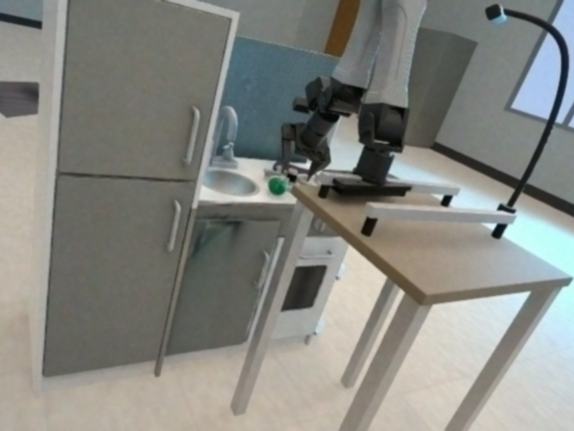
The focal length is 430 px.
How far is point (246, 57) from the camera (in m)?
1.134
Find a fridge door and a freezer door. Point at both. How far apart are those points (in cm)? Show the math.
Fridge door: pixel (98, 314), depth ≈ 93.4 cm
Freezer door: pixel (145, 114), depth ≈ 77.1 cm
Difference in the image plane ≈ 41.9 cm
Depth difference = 93.4 − 77.1 = 16.3 cm
Distance = √(difference in the image plane² + depth difference²) = √(41.9² + 16.3²) = 45.0 cm
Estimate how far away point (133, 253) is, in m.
0.899
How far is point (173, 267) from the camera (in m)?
0.963
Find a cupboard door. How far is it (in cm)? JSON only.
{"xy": [220, 270], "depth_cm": 103.8}
